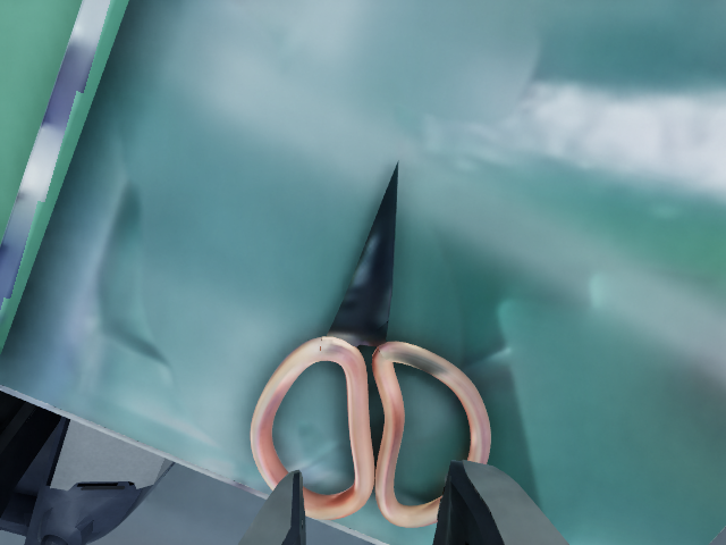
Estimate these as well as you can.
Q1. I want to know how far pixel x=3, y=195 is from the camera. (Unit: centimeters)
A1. ~13.0 cm

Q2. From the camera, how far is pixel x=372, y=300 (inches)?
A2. ~5.3 in

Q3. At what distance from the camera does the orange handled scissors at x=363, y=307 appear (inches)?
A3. ~5.4 in

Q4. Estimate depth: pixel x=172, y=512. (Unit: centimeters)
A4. ~109.6 cm

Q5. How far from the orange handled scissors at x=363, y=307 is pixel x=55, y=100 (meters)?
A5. ~0.102 m

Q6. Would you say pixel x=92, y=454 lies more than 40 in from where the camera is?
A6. no

